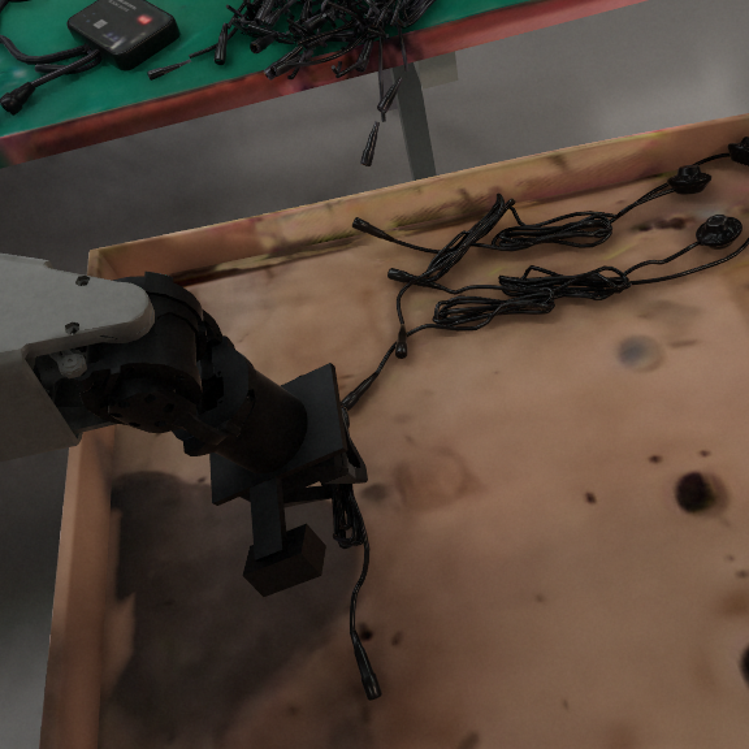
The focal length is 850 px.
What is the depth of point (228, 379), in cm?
50.7
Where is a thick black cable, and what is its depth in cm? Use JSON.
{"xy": [38, 60], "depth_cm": 85.4}
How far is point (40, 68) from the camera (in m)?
0.843
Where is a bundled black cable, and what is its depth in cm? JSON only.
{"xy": [497, 307], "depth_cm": 75.2}
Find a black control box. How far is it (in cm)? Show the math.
Pixel: (121, 37)
Edge pixels: (1, 105), (158, 7)
Size in pixels = √((158 − 1)² + (105 − 7)²) = 185 px
Physical size ≈ 18.1 cm
Distance = focal length × physical size / size in pixels = 850 × 18.1 / 185 = 83.2 cm
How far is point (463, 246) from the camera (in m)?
0.787
